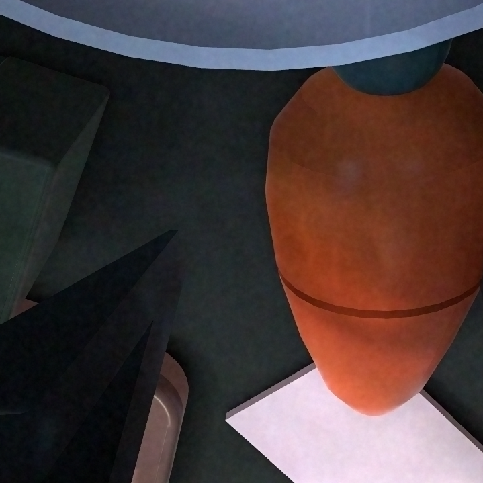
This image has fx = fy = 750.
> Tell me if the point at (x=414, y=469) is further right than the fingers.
Yes.
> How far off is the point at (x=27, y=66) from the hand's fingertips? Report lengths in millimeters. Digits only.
68
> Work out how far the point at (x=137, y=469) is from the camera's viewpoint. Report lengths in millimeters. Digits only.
187
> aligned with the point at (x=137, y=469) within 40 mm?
No.
